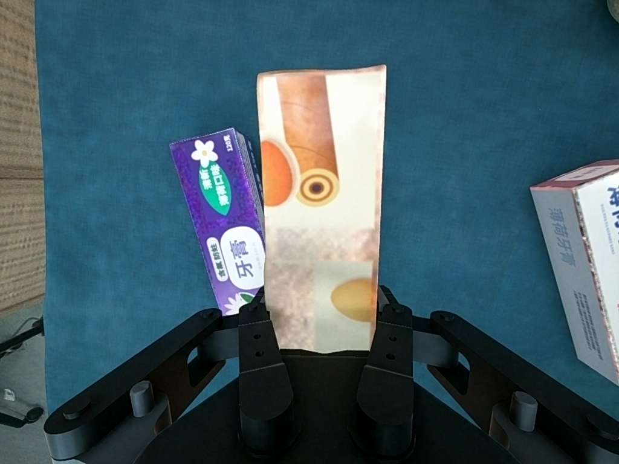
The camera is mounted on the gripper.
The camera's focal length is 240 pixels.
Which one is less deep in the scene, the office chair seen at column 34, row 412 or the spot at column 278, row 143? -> the spot at column 278, row 143
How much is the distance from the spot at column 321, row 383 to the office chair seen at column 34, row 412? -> 200.0 centimetres
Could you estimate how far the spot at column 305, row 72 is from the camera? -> 9.7 centimetres
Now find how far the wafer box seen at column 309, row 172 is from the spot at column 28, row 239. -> 113.5 centimetres
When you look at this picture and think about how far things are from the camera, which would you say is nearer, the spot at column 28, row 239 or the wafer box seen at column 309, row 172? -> the wafer box seen at column 309, row 172
